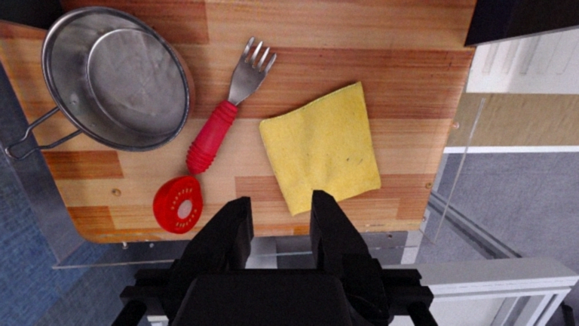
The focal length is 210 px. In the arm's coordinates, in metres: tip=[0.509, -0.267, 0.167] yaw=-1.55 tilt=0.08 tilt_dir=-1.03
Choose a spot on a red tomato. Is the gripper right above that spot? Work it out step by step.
Red tomato: at (181, 193)
Spot straight below the gripper: (278, 154)
Error right in the picture ≈ -0.090 m
Error up in the picture ≈ -0.026 m
Picture right, in the arm's axes = (cos(yaw), sin(yaw)) = (cos(-1.55), sin(-1.55)) = (0.021, -1.000)
Picture up, in the arm's axes = (-sin(yaw), cos(yaw)) = (1.000, 0.021)
Move = error right × picture right + error up × picture up = -0.090 × (0.021, -1.000) + (-0.026) × (1.000, 0.021) = (-0.028, 0.089) m
New position = tip + move = (0.509, -0.267) + (-0.028, 0.089) = (0.481, -0.178) m
Distance to move = √((-0.028)² + 0.089²) = 0.093 m
Lined up (within 0.02 m)? 0.093 ≥ 0.02, so no
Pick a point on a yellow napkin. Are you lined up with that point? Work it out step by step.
Yellow napkin: at (312, 137)
Spot straight below the gripper: (278, 154)
Error right in the picture ≈ 0.033 m
Error up in the picture ≈ 0.017 m
Picture right, in the arm's axes = (cos(yaw), sin(yaw)) = (cos(-1.55), sin(-1.55)) = (0.021, -1.000)
Picture up, in the arm's axes = (-sin(yaw), cos(yaw)) = (1.000, 0.021)
Move = error right × picture right + error up × picture up = 0.033 × (0.021, -1.000) + 0.017 × (1.000, 0.021) = (0.018, -0.033) m
New position = tip + move = (0.509, -0.267) + (0.018, -0.033) = (0.527, -0.300) m
Distance to move = √(0.018² + (-0.033)²) = 0.038 m
Lined up (within 0.02 m)? 0.038 ≥ 0.02, so no
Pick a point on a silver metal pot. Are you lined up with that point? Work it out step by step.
Silver metal pot: at (90, 75)
Spot straight below the gripper: (278, 154)
Error right in the picture ≈ -0.156 m
Error up in the picture ≈ 0.073 m
Picture right, in the arm's axes = (cos(yaw), sin(yaw)) = (cos(-1.55), sin(-1.55)) = (0.021, -1.000)
Picture up, in the arm's axes = (-sin(yaw), cos(yaw)) = (1.000, 0.021)
Move = error right × picture right + error up × picture up = -0.156 × (0.021, -1.000) + 0.073 × (1.000, 0.021) = (0.070, 0.158) m
New position = tip + move = (0.509, -0.267) + (0.070, 0.158) = (0.579, -0.109) m
Distance to move = √(0.070² + 0.158²) = 0.173 m
Lined up (within 0.02 m)? 0.173 ≥ 0.02, so no
